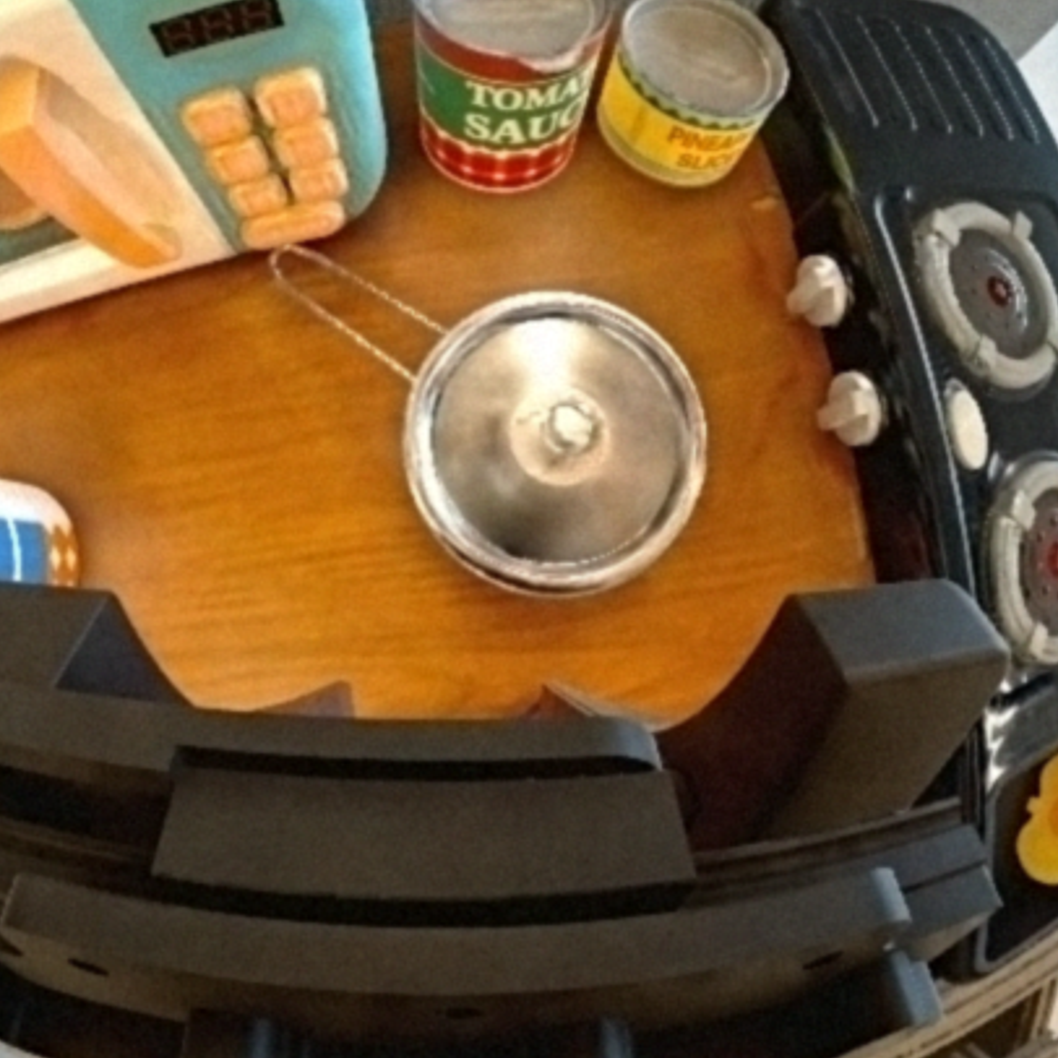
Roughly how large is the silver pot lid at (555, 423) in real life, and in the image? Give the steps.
Real span ≈ 9.8 cm
Endpoints: (555, 291), (555, 593)
Span in pixels = 593 − 291 = 302 px
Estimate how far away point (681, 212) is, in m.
0.262
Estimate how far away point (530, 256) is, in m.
0.257
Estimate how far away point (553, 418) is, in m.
0.201
